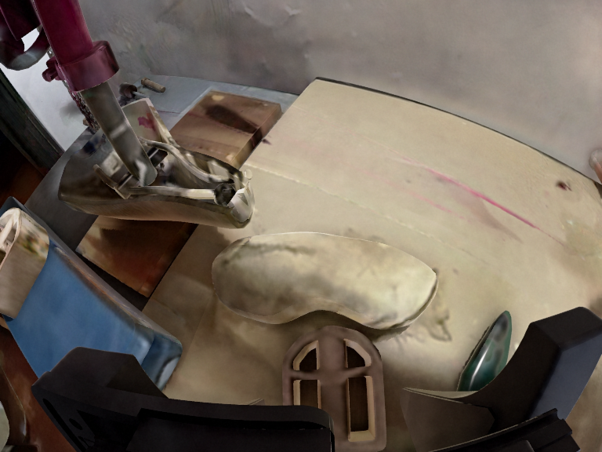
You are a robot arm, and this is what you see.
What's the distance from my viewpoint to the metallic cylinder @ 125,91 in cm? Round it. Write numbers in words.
Thirty-nine centimetres.
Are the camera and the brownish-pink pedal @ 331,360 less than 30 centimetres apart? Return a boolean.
True
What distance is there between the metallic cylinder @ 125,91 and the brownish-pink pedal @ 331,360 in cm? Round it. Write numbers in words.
Forty-eight centimetres.
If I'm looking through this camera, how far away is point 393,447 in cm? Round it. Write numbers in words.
Fifteen centimetres.
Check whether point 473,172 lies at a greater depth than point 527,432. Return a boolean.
True
